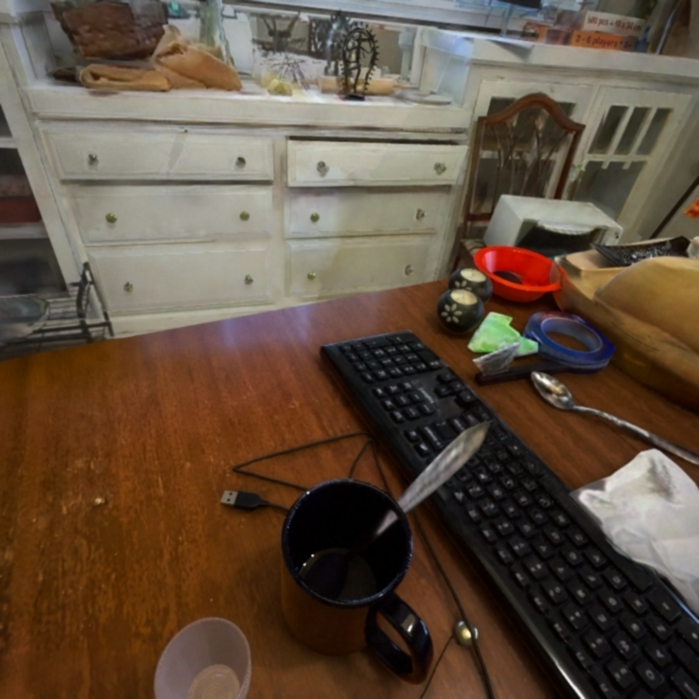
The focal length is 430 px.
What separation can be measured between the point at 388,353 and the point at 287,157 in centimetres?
120.5

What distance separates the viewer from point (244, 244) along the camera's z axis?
5.496 feet

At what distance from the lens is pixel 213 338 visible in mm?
557

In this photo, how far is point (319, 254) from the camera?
178.0cm

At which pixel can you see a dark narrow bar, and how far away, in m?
(498, 365), 0.528 m

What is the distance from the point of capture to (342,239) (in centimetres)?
177.3

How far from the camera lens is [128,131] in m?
1.333

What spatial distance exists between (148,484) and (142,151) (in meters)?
1.314

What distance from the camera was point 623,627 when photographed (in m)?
0.316

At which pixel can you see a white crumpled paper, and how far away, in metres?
[644, 517], 0.388 metres

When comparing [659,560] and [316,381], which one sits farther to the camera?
[316,381]

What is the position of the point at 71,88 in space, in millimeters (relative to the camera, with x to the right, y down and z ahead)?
(-797, -747, 1240)

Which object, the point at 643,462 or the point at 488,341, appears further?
the point at 488,341

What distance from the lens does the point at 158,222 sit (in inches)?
59.59

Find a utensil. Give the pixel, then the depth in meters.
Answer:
(452, 464), 0.276 meters

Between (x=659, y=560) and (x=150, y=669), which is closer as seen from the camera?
(x=150, y=669)

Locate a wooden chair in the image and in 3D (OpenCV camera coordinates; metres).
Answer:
(486, 121), at (0.490, -0.815, 1.547)

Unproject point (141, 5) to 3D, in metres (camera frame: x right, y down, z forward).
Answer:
(-0.616, -1.020, 1.281)

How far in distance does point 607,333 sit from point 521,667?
0.446m

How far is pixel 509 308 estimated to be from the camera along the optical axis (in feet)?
2.233

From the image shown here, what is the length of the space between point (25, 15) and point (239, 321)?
1402mm
